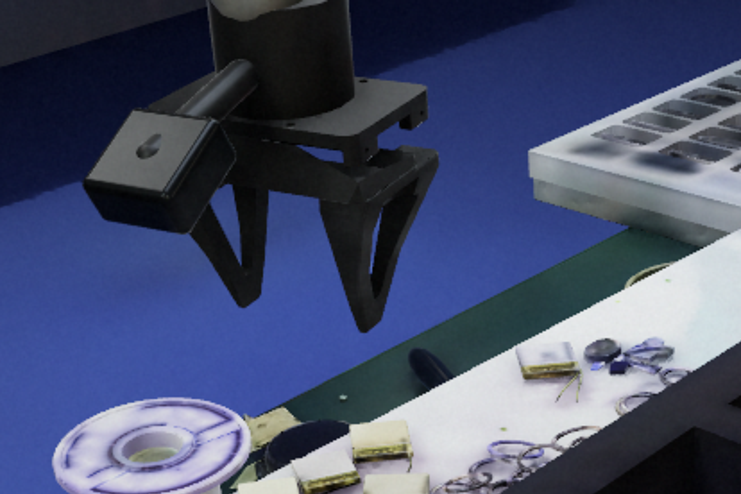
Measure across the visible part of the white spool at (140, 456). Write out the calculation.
Physical size ≈ 6.3 cm
Edge pixels: (54, 456), (248, 456)
Size in pixels = 248 − 54 = 194 px
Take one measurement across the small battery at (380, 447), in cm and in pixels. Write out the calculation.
Physical size ≈ 2.3 cm
Edge pixels: (352, 450), (411, 445)
Size in pixels = √((411 − 352)² + (450 − 445)²) = 59 px
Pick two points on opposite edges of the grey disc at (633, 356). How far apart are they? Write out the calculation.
Physical size ≈ 3.6 cm
Edge pixels: (583, 356), (670, 356)
Size in pixels = 670 − 583 = 87 px
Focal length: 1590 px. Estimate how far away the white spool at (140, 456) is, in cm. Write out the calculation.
Depth = focal length × physical size / size in pixels = 1590 × 6.3 / 194 = 51.6 cm
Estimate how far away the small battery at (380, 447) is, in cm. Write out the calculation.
Depth = focal length × physical size / size in pixels = 1590 × 2.3 / 59 = 62.0 cm
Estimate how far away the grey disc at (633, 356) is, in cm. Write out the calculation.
Depth = focal length × physical size / size in pixels = 1590 × 3.6 / 87 = 65.8 cm
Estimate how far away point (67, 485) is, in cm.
49.2
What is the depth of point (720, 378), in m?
0.560
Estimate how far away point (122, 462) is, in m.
0.502
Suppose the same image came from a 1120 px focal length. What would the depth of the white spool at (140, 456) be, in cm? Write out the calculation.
Depth = focal length × physical size / size in pixels = 1120 × 6.3 / 194 = 36.4 cm
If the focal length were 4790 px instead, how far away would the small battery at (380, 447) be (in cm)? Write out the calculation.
Depth = focal length × physical size / size in pixels = 4790 × 2.3 / 59 = 186.7 cm
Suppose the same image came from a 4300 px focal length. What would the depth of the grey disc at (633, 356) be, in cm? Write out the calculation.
Depth = focal length × physical size / size in pixels = 4300 × 3.6 / 87 = 177.9 cm
